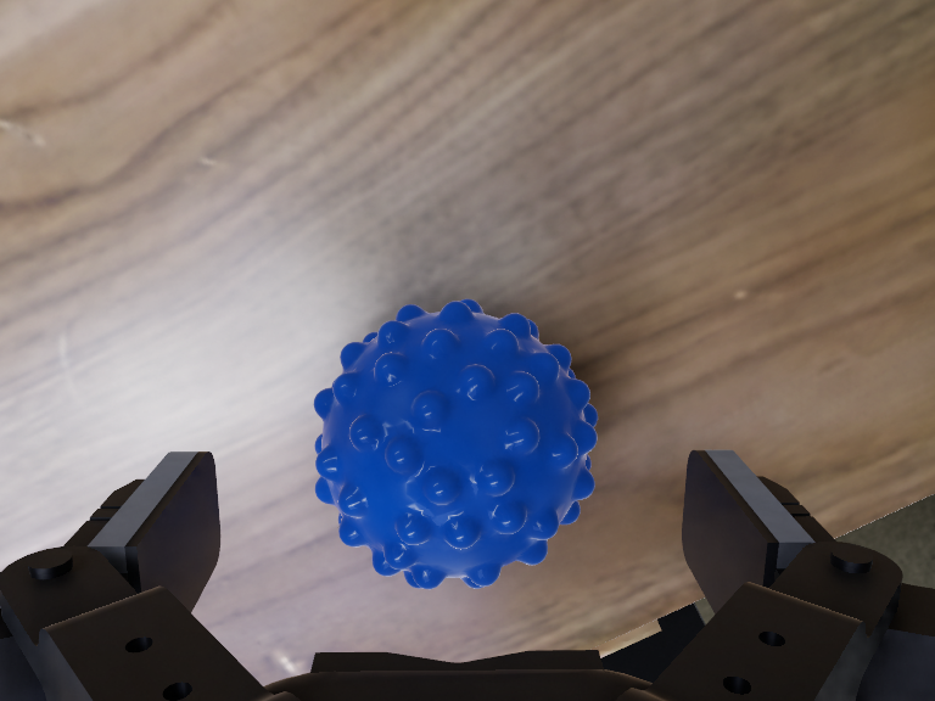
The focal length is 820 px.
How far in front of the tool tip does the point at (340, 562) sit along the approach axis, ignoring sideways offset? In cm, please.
Around 5.5 cm.
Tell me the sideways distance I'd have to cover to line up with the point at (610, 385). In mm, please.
40 mm to the right.
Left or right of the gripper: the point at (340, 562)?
Left.
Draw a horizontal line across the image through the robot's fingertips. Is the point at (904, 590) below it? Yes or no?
Yes.
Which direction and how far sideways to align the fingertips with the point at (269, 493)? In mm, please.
48 mm to the left.
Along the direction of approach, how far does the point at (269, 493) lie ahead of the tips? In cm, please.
Around 5.5 cm.
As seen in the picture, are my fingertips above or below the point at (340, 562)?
Above.
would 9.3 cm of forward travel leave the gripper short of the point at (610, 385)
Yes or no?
No.
